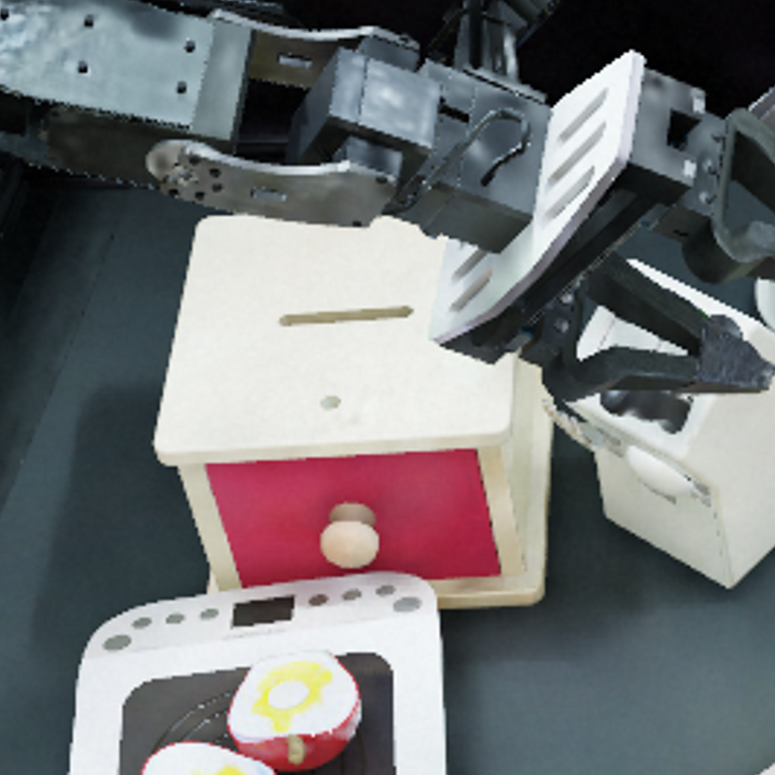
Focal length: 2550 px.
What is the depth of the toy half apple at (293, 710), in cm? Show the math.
Real span ≈ 5.4 cm
Endpoints: (230, 710), (361, 710)
Span in pixels = 361 - 230 = 131 px
Depth = focal length × real span / span in pixels = 2550 × 5.4 / 131 = 105.1 cm
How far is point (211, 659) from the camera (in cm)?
106.3
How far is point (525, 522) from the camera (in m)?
1.118
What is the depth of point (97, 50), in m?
0.791
